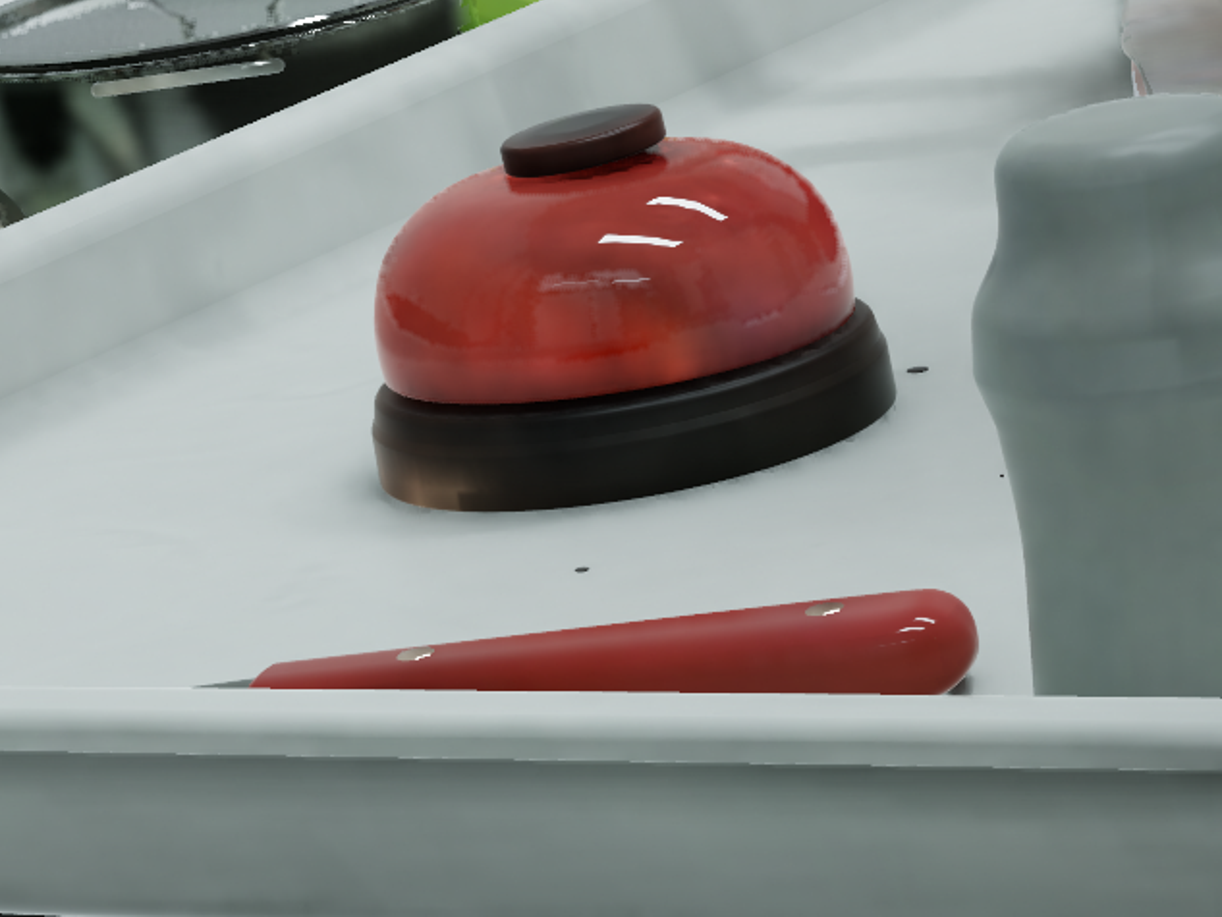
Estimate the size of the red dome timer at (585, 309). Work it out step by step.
True size ≈ 6.5 cm
Endpoints: (376, 352), (849, 257)
Size in pixels = √((849 - 376)² + (352 - 257)²) = 482 px
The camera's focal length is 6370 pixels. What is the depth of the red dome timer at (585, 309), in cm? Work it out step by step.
Depth = focal length · true size / size in pixels = 6370 · 6.5 / 482 = 85.9 cm
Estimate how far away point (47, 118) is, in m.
1.083
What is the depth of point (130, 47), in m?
1.078
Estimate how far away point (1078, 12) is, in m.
1.136
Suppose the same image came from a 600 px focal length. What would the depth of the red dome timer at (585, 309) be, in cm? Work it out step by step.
Depth = focal length · true size / size in pixels = 600 · 6.5 / 482 = 8.1 cm
